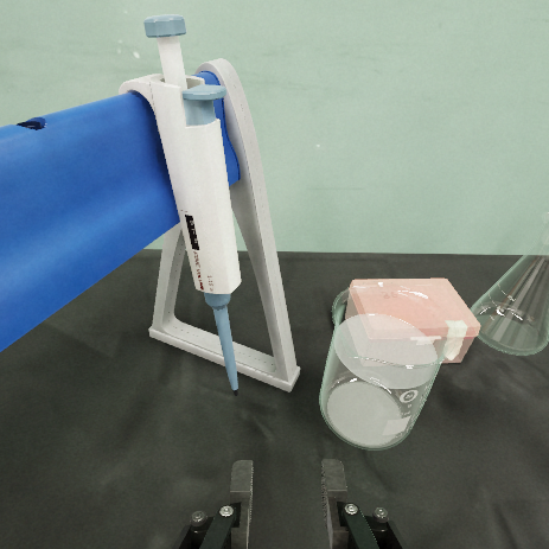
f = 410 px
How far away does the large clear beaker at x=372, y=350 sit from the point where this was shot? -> 32.2 centimetres
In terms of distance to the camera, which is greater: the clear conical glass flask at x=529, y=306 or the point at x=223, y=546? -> The clear conical glass flask at x=529, y=306
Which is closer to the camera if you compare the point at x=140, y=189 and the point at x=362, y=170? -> The point at x=140, y=189
